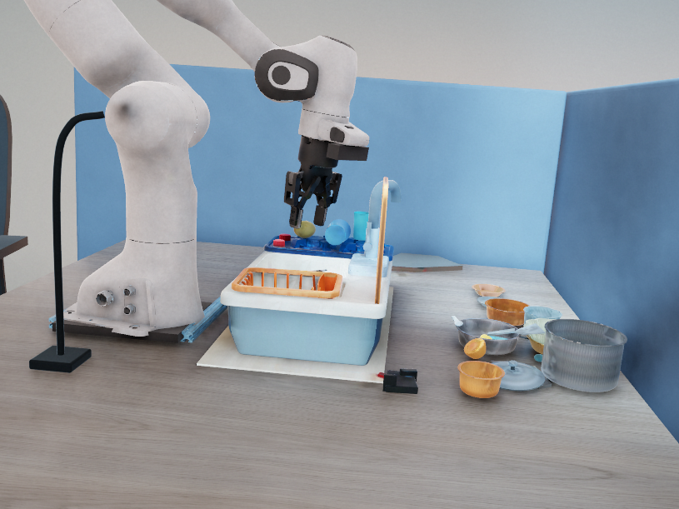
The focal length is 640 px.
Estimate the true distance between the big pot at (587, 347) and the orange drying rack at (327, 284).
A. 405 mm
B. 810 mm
A
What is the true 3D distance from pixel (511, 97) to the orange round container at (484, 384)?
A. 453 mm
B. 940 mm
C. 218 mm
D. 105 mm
B
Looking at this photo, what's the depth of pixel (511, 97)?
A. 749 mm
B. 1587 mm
B
